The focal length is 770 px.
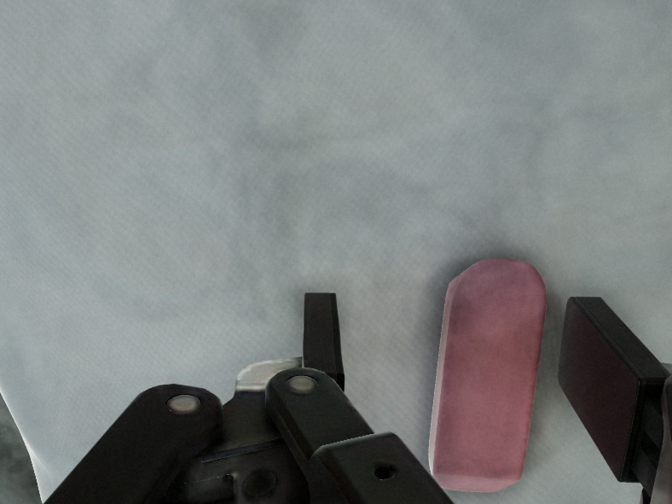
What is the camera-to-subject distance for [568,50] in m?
0.16

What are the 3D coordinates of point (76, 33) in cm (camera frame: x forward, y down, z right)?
(15.7, -4.5, -5.4)

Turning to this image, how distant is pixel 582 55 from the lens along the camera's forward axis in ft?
0.54

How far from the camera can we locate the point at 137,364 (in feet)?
0.61

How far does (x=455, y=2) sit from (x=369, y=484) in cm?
10.5

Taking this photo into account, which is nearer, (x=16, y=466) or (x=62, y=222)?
(x=62, y=222)

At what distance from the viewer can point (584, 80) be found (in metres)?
0.17

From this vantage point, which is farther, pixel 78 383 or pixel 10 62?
pixel 78 383

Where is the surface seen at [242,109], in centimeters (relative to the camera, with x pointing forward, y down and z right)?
(15.9, -3.0, -1.9)

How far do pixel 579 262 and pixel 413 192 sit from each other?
0.04 meters

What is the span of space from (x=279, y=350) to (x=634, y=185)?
8.9 cm

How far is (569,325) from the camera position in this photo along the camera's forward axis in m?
0.17

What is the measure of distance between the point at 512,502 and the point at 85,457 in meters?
0.12

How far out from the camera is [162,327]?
7.00 inches

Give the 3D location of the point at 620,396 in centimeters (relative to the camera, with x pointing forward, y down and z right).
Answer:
(14.1, 2.6, 5.1)

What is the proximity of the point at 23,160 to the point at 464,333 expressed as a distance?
105 millimetres

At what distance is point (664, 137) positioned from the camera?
175 millimetres

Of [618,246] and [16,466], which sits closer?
[618,246]

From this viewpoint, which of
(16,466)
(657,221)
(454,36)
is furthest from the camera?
(16,466)

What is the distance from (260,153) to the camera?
0.530ft

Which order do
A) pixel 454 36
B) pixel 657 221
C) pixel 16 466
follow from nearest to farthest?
pixel 454 36, pixel 657 221, pixel 16 466

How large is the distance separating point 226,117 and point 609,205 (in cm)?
8.9

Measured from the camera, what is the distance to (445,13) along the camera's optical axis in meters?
0.16
